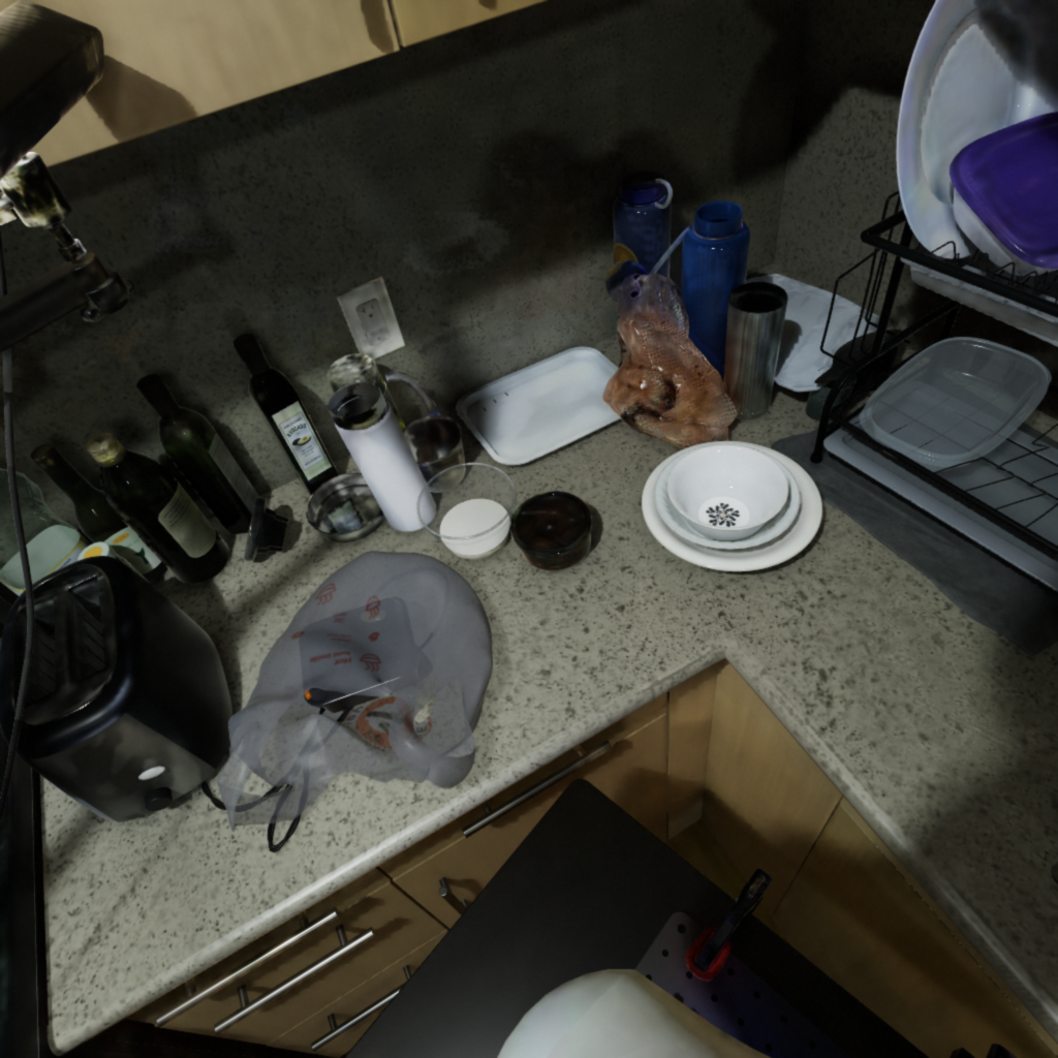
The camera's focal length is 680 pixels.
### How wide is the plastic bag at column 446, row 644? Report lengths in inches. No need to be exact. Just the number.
11

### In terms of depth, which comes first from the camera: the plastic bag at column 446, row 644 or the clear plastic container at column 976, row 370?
plastic bag

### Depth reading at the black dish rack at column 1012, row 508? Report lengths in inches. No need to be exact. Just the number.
32

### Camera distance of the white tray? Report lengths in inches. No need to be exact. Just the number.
44

